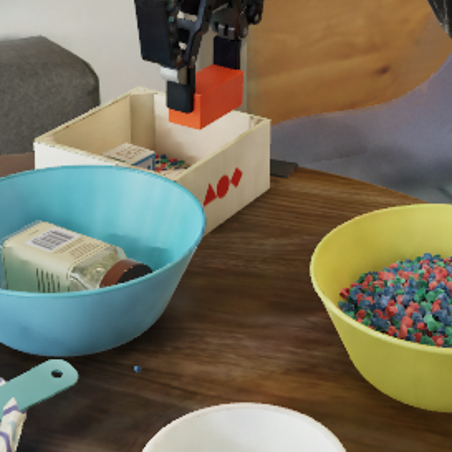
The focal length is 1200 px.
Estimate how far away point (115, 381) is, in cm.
74.0
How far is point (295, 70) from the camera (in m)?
2.716
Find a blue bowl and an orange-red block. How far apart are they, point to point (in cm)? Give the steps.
Blue bowl: pixel (144, 232), depth ≈ 85.2 cm
Orange-red block: pixel (219, 85), depth ≈ 89.9 cm
Difference in the image plane ≈ 11.5 cm
Depth difference = 89.9 − 85.2 = 4.7 cm
Total distance = √(difference in the image plane² + depth difference²) = √(11.5² + 4.7²) = 12.4 cm
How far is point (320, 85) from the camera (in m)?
2.771
